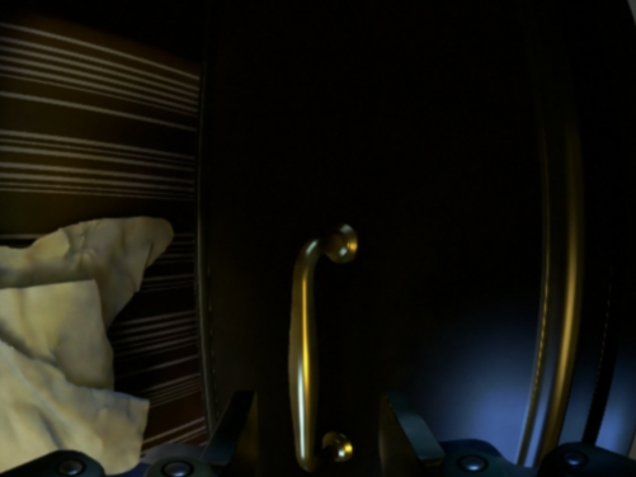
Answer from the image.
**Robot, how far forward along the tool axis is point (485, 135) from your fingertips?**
2.3 centimeters.

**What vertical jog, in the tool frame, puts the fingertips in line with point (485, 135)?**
9.0 centimeters up.

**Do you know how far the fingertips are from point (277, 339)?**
8.2 centimeters.

